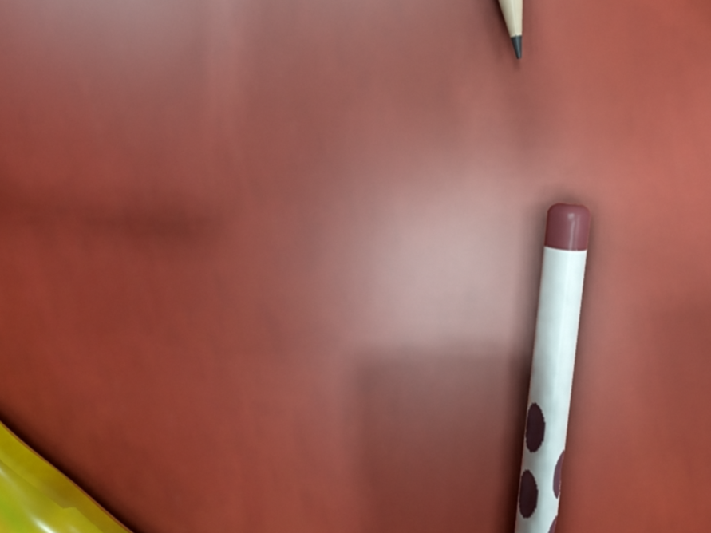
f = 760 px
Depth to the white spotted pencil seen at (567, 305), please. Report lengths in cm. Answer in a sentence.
Seen from the camera, the white spotted pencil seen at (567, 305) lies at a depth of 14.0 cm.
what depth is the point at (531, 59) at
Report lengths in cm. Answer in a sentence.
The camera sees the point at (531, 59) at a depth of 14.1 cm.
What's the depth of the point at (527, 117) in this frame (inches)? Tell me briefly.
The point at (527, 117) sits 5.6 in from the camera.
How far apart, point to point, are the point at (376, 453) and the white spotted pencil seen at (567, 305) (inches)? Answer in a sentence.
The estimated distance from the white spotted pencil seen at (567, 305) to the point at (376, 453) is 1.9 in.
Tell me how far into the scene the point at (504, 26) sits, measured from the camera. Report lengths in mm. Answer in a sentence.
The point at (504, 26) lies at roughly 140 mm from the camera.
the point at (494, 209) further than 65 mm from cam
yep
